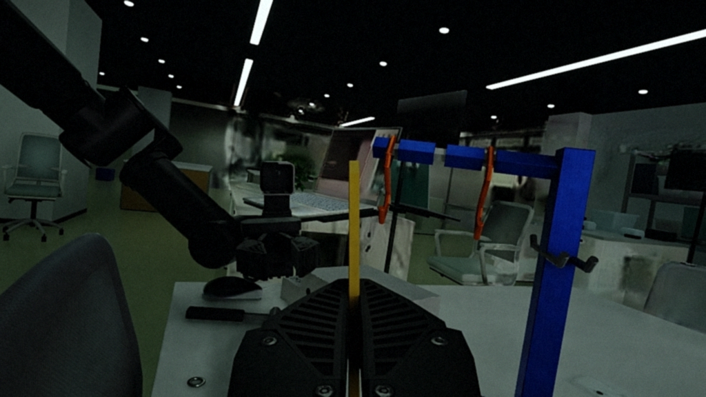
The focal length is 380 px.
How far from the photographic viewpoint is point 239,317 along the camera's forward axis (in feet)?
2.009

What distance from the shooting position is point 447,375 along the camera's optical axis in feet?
0.298

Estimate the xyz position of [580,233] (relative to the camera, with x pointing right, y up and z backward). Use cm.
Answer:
(21.7, -3.4, -36.0)

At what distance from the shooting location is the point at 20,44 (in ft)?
1.509

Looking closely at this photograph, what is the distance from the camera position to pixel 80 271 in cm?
38.1

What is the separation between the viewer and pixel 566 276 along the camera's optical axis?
0.364 meters

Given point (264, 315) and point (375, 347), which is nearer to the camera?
point (375, 347)

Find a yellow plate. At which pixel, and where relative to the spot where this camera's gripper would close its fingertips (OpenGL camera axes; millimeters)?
(353, 354), offset (0, -10, 18)

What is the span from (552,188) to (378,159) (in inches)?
26.55

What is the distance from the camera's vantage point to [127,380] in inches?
18.19

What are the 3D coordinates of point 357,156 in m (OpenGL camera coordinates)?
(0.013, 0.122, -1.103)

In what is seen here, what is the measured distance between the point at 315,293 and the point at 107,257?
439 mm

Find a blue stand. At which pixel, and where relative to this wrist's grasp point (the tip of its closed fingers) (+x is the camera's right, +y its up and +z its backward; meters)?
(565, 224), offset (0.204, 0.021, -0.210)

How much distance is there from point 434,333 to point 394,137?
1.051ft

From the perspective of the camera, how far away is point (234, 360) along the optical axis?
97 millimetres

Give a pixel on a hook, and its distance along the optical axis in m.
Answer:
[387,174], 0.404 m

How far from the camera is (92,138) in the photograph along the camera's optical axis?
572 millimetres

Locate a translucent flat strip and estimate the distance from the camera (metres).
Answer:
(584, 381), 0.572 metres

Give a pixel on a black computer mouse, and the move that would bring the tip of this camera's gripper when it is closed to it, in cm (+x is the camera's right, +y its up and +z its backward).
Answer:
[223, 289], offset (-24.2, -12.3, -55.1)

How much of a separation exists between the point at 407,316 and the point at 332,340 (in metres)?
0.027

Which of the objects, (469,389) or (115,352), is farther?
(115,352)

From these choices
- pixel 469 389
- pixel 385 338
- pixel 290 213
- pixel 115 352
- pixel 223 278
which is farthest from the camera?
pixel 223 278
